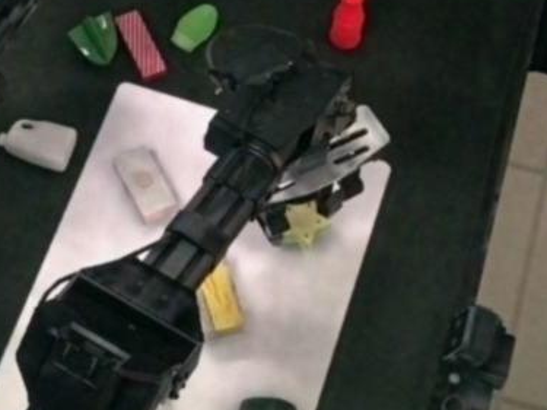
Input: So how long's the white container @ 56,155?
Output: The real-world length of the white container @ 56,155 comes to approximately 6 centimetres.
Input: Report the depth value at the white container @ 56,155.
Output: The white container @ 56,155 sits 148 centimetres from the camera.
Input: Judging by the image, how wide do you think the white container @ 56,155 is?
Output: The estimated width of the white container @ 56,155 is 4 centimetres.
